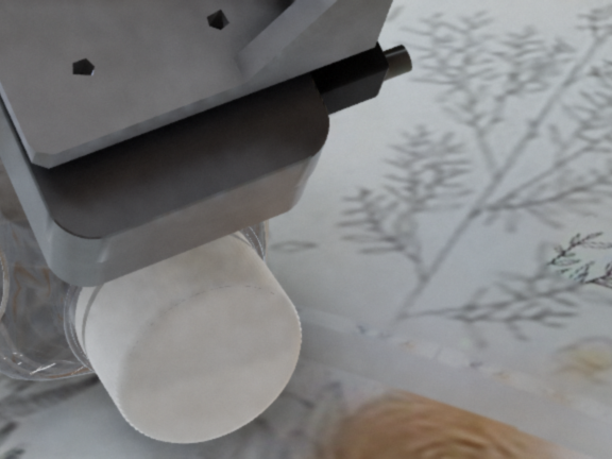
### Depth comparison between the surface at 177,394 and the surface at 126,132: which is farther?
The surface at 177,394 is more distant.

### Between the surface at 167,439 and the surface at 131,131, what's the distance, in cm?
My estimate is 9.8 cm.

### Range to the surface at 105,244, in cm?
Depth: 30.7 cm.

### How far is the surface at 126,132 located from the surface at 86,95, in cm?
0.7 cm or so.

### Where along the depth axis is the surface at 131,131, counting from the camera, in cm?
Close to 30.4 cm.

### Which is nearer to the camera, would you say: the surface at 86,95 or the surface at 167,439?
Should be the surface at 86,95.

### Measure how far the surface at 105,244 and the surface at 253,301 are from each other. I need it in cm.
Just about 7.4 cm.

